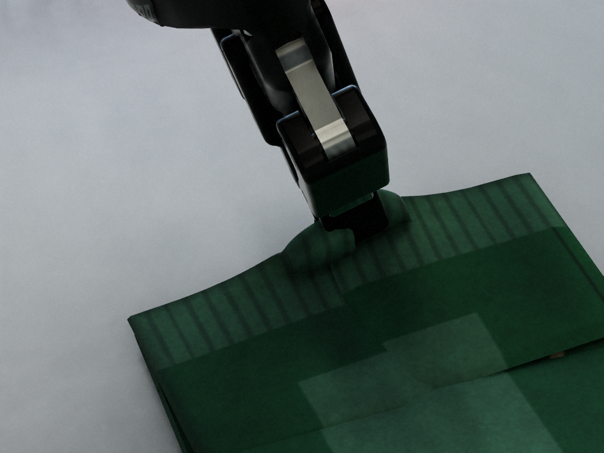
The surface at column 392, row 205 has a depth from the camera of 62.6 cm.
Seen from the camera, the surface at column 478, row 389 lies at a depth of 57.7 cm.
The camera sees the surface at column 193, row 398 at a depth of 58.6 cm.
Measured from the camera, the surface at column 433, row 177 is 72.2 cm away.
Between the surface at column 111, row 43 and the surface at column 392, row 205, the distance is 28.1 cm.
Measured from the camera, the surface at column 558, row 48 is 81.3 cm away.
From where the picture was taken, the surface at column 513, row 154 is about 73.1 cm away.
